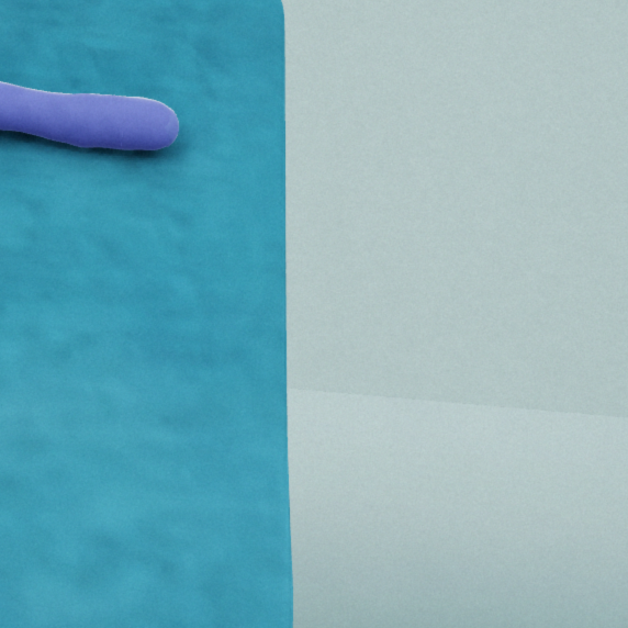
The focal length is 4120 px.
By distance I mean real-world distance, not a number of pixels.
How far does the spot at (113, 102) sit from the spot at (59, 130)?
0.02 meters.

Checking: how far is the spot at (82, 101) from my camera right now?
1.25 meters.

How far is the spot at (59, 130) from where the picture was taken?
1.25 meters.

